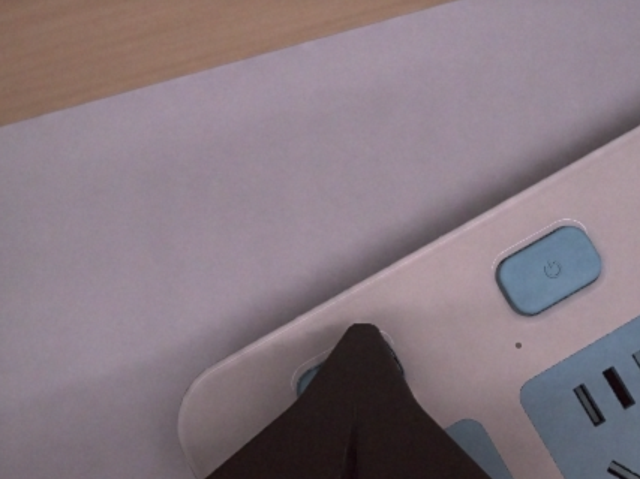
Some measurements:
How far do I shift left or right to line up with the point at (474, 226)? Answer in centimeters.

2.0 centimetres to the right

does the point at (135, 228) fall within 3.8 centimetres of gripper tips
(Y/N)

N

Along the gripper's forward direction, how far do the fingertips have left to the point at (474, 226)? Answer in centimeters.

1.8 centimetres

